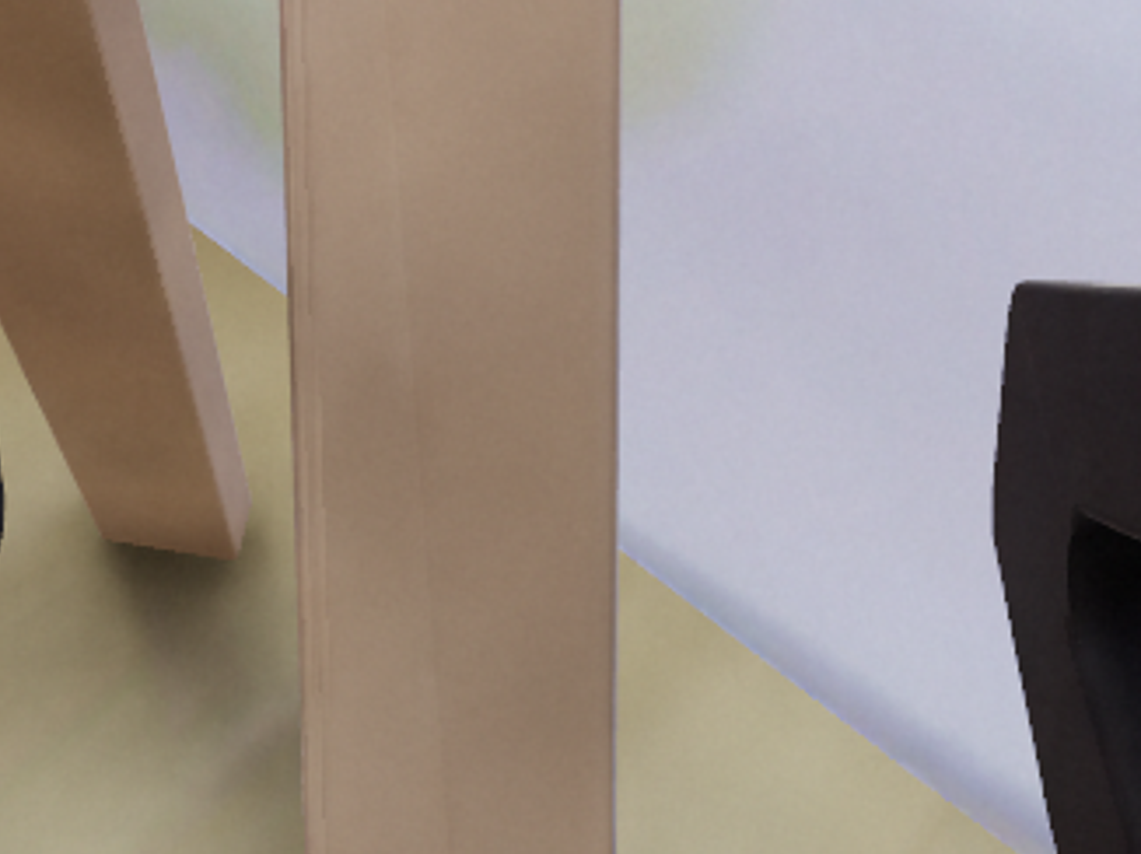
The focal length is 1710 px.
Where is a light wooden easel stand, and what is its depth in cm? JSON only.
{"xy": [498, 222], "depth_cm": 9.3}
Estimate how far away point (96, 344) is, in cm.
20.4
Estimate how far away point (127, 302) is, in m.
0.193
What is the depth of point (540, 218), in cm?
9.3
